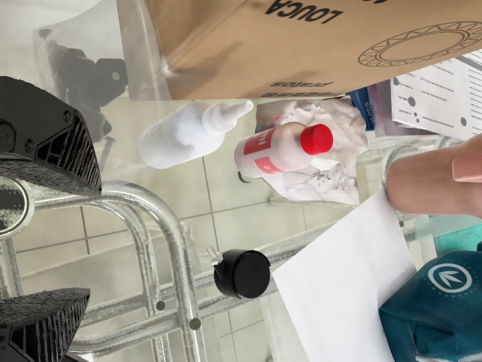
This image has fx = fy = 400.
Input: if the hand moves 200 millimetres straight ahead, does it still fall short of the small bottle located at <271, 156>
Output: no
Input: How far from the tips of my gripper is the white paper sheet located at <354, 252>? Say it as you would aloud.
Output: three hundred fifty-one millimetres
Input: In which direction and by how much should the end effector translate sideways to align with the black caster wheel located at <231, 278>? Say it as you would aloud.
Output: right: fifty-one millimetres
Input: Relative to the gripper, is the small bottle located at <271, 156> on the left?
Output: no
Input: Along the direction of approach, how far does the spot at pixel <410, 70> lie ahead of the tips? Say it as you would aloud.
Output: one hundred seventy-nine millimetres
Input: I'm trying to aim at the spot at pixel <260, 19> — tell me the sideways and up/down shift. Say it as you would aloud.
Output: right: eighty-five millimetres / up: one hundred nineteen millimetres
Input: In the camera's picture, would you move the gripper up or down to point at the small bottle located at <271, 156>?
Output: up
